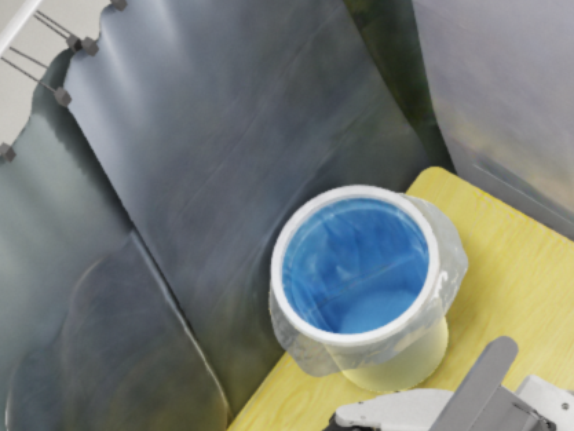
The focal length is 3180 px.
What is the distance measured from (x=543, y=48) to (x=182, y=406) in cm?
71.8

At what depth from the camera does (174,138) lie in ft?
13.204

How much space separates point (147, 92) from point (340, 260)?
69.3 centimetres

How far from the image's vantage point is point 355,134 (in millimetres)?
4502

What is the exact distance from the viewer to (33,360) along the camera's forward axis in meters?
4.006

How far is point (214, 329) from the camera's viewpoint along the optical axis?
172.04 inches

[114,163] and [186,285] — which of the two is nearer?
[114,163]

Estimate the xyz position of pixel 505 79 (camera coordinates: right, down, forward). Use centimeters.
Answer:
(29.9, -18.6, 434.2)

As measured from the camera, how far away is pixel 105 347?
4171mm

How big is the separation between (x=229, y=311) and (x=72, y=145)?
63.6 cm

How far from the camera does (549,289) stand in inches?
179.98

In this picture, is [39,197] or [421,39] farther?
[421,39]

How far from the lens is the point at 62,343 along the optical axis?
158.78 inches

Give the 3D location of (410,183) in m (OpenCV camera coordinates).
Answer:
(0.185, -0.047, 4.737)

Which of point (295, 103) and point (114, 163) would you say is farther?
point (295, 103)

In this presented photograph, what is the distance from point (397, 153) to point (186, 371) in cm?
53.5

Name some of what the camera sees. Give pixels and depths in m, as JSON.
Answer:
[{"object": "white trash bin", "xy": [377, 322], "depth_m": 4.602}]

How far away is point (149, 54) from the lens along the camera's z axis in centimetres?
387.0
